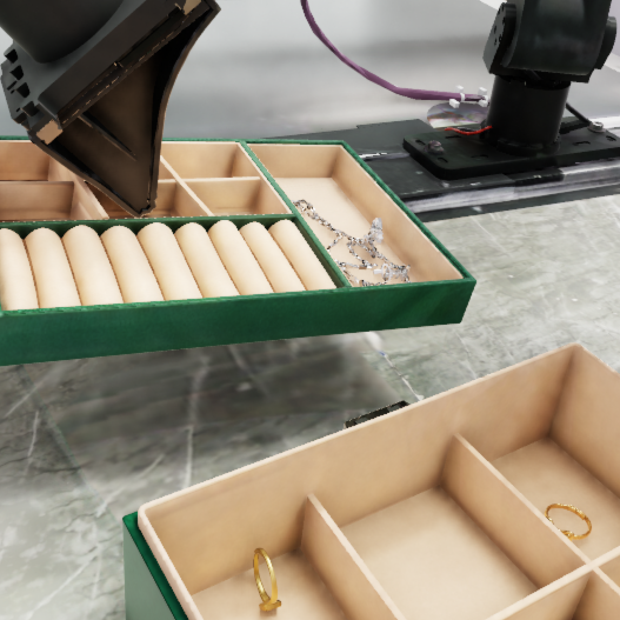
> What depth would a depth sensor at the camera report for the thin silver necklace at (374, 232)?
44.0cm from the camera.
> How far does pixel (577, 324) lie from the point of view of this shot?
Roughly 53.6cm from the viewpoint.
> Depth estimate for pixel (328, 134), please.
It's roughly 73.1cm from the lens.
